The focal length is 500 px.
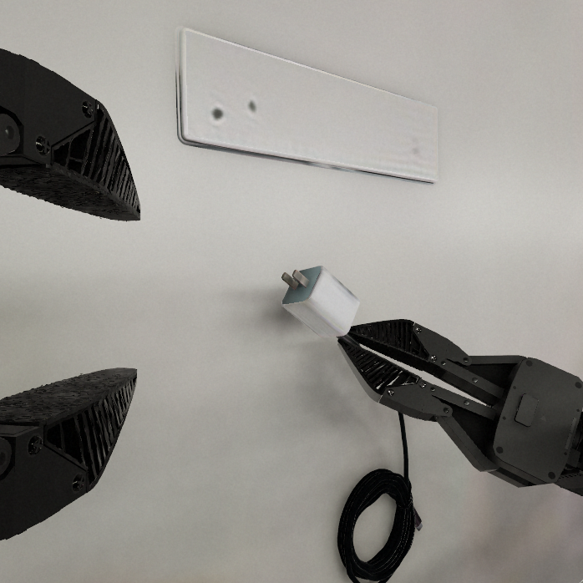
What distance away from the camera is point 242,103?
39.1cm

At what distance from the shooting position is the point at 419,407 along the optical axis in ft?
1.184

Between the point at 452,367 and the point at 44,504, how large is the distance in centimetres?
30.6

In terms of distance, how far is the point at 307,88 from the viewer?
1.410 feet

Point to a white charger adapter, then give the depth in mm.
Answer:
(322,291), 365 mm

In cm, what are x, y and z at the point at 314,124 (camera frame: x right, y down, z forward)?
(2.0, -14.7, 43.4)

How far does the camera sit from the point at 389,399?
0.367 m

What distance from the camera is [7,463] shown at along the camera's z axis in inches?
4.44

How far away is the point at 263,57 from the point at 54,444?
358 mm

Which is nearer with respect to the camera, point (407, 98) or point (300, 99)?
point (300, 99)

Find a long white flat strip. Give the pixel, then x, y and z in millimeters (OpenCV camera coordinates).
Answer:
[281, 115], at (-8, -147, 414)

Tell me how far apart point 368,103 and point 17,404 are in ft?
1.387

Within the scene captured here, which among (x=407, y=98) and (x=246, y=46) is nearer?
(x=246, y=46)

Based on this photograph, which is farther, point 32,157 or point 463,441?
point 463,441

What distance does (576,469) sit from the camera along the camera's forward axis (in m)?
0.328

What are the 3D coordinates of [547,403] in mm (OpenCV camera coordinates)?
(178, 78, 343)

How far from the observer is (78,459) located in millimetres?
142

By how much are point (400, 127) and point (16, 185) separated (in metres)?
0.426

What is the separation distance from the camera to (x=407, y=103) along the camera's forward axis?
0.505 m
